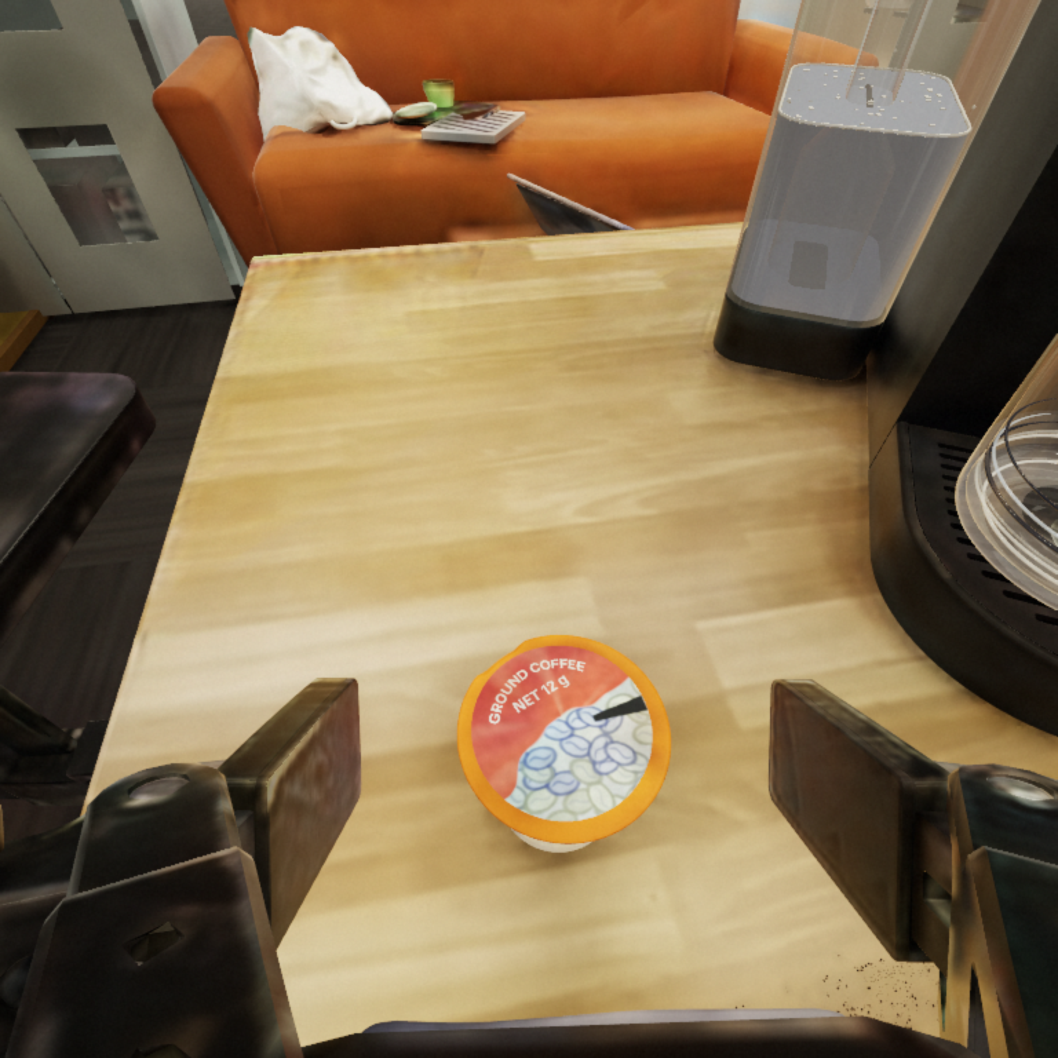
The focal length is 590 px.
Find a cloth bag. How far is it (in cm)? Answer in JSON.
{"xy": [339, 102], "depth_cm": 160.0}
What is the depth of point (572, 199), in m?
1.603
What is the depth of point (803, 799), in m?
0.091
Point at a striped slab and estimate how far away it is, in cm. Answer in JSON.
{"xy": [500, 128], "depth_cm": 151.5}
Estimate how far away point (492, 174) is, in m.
1.523
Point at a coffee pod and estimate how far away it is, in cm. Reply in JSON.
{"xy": [553, 703], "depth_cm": 14.5}
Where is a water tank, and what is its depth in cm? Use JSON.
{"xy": [849, 98], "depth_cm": 22.8}
